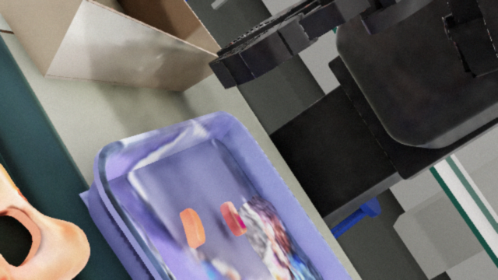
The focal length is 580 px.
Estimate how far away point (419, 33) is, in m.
0.608
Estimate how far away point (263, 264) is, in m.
0.558
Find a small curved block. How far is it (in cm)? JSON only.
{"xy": [233, 222], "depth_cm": 52.6}
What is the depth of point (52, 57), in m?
0.439
